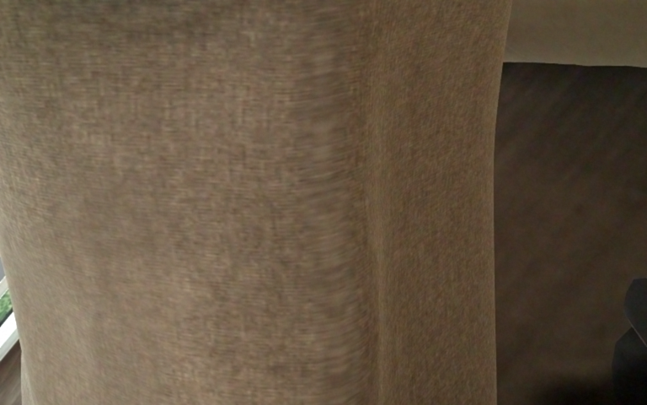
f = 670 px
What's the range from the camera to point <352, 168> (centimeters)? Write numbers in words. Eleven centimetres
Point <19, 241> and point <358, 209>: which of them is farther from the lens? Point <19, 241>
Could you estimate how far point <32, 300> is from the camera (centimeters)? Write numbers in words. Fifteen centimetres
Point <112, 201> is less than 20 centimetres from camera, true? Yes
